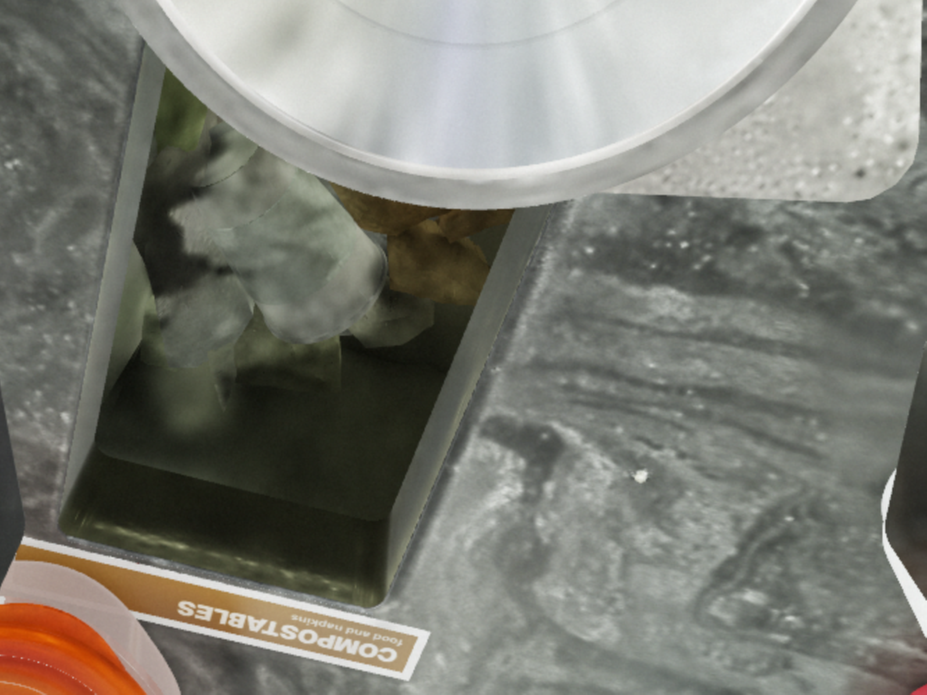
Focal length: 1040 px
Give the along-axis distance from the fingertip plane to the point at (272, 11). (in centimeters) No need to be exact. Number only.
7
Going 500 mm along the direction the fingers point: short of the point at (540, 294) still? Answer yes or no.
No.
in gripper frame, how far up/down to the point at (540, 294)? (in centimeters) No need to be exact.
down: 10
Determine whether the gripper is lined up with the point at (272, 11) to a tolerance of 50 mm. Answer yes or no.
Yes.
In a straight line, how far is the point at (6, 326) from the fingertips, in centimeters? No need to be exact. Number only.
31
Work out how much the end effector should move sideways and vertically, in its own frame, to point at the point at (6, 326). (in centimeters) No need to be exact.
left: 14 / down: 12
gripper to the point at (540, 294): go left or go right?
right
